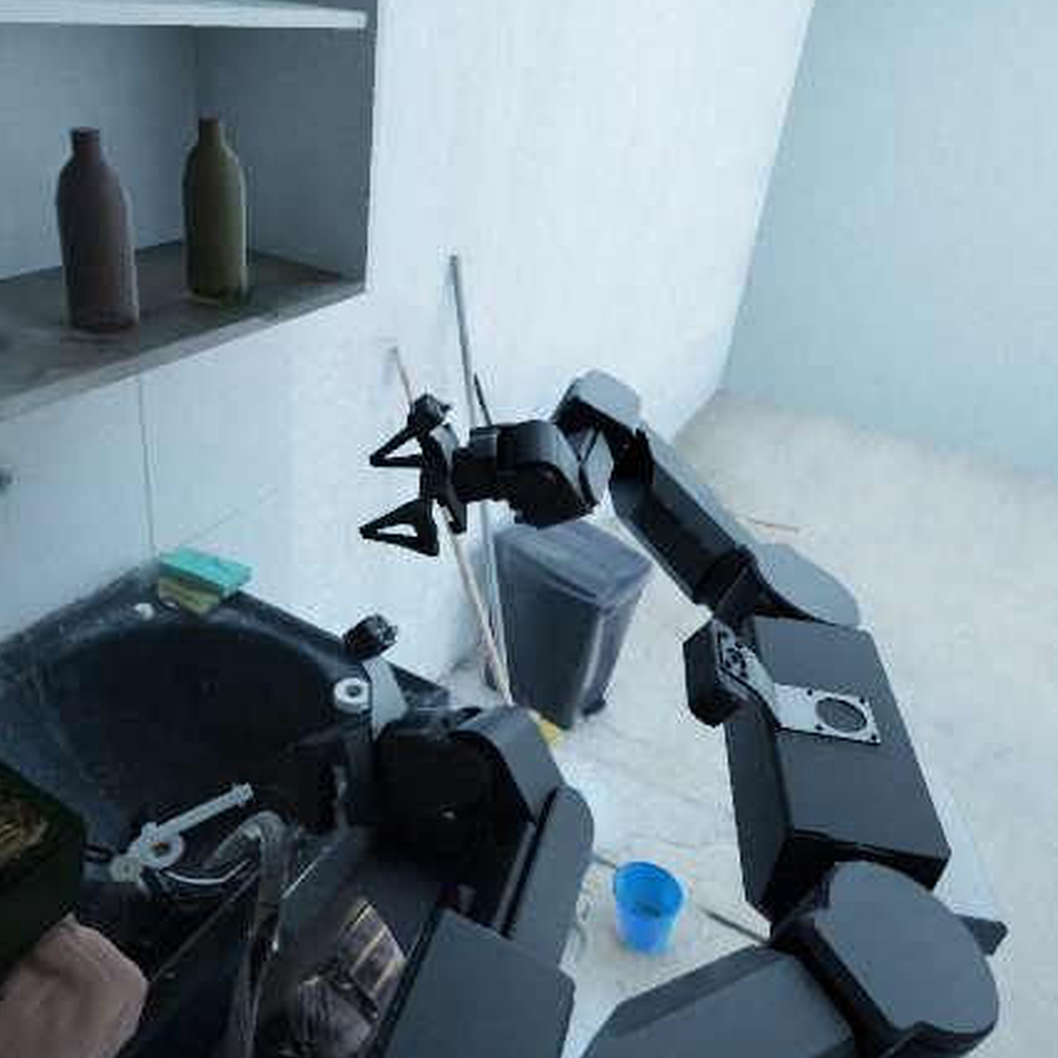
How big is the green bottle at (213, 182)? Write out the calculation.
True size ≈ 18.4 cm
Edge pixels: (213, 116), (213, 299)
Apparent size = 299 - 116 = 183 px
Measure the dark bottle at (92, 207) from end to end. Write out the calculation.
True size ≈ 18.4 cm
Edge pixels: (86, 126), (103, 334)
Apparent size = √((103 - 86)² + (334 - 126)²) = 209 px
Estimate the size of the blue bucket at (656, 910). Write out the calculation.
True size ≈ 18.8 cm
Edge pixels: (648, 861), (648, 953)
Apparent size = 953 - 861 = 92 px
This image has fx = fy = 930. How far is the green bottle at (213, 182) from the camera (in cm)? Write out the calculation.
Depth = focal length · true size / apparent size = 930 · 18.4 / 183 = 93.5 cm
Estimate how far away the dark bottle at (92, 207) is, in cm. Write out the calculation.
Depth = focal length · true size / apparent size = 930 · 18.4 / 209 = 81.9 cm
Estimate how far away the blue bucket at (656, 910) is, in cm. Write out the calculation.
Depth = focal length · true size / apparent size = 930 · 18.8 / 92 = 190.0 cm
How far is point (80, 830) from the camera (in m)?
0.761
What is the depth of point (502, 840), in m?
0.585
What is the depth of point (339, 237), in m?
1.144
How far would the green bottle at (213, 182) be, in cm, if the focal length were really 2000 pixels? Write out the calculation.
Depth = focal length · true size / apparent size = 2000 · 18.4 / 183 = 201.1 cm
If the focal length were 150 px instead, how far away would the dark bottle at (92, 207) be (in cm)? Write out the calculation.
Depth = focal length · true size / apparent size = 150 · 18.4 / 209 = 13.2 cm
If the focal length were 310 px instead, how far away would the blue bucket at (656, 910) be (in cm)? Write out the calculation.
Depth = focal length · true size / apparent size = 310 · 18.8 / 92 = 63.3 cm
